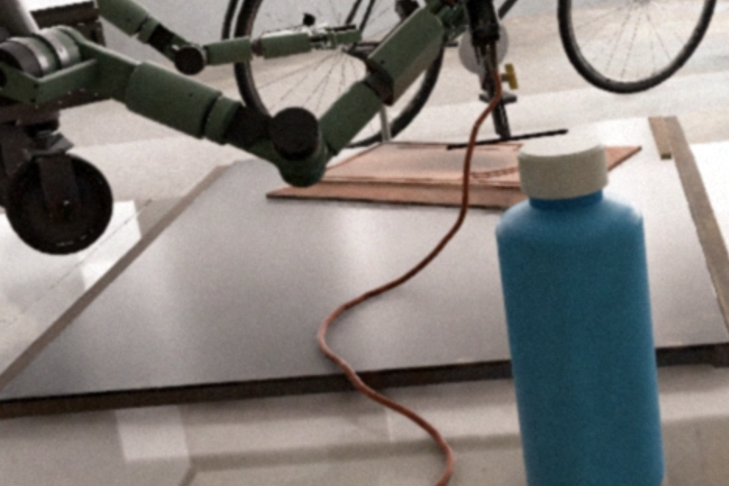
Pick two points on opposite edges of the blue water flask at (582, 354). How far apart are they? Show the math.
Physical size ≈ 10.9 cm
Edge pixels: (512, 362), (653, 347)
Size in pixels = √((653 − 512)² + (362 − 347)²) = 142 px
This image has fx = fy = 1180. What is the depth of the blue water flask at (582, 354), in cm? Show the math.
Distance from the camera = focal length × physical size ÷ size in pixels = 1180 × 10.9 ÷ 142 = 90.6 cm
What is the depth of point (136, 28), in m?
2.20
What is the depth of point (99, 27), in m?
1.60
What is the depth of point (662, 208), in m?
1.54
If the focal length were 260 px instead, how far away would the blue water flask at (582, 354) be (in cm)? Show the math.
Distance from the camera = focal length × physical size ÷ size in pixels = 260 × 10.9 ÷ 142 = 20.0 cm
